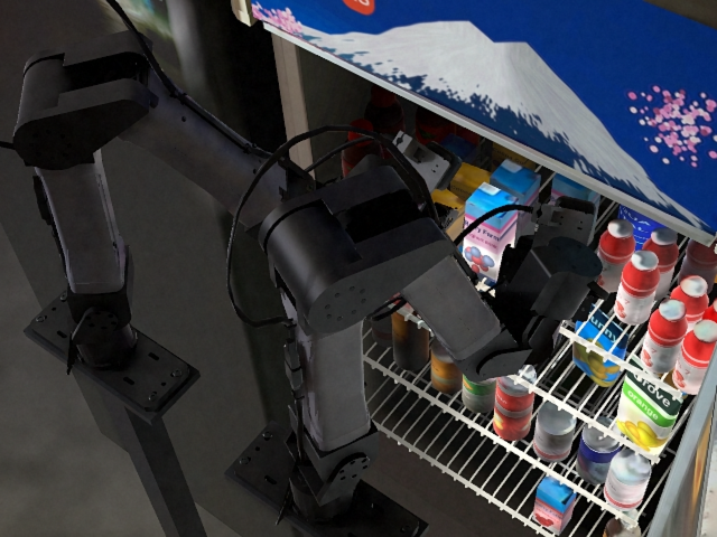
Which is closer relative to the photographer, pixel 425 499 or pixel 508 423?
pixel 508 423

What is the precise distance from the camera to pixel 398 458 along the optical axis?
1.87 metres

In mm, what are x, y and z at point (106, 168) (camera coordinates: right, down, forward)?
(-343, -137, 1507)

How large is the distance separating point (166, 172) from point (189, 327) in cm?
38.7

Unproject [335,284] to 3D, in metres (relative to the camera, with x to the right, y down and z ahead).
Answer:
(-0.017, 0.012, 0.810)

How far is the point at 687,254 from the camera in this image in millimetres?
1244

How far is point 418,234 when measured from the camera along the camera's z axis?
2.747 feet

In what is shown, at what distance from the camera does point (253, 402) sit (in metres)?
1.76

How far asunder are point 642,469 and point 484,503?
43.8cm

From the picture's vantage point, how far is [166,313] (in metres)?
1.75

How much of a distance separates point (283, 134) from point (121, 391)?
0.39 m

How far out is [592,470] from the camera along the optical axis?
1.47 m

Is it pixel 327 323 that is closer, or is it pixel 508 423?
pixel 327 323

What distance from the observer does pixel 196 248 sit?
149.8 cm

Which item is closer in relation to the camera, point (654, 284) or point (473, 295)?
point (473, 295)

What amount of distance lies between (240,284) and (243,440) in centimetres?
51.2

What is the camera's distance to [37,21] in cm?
134.1

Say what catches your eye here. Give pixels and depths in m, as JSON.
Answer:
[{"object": "white wire shelf", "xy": [546, 395], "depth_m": 1.377}]
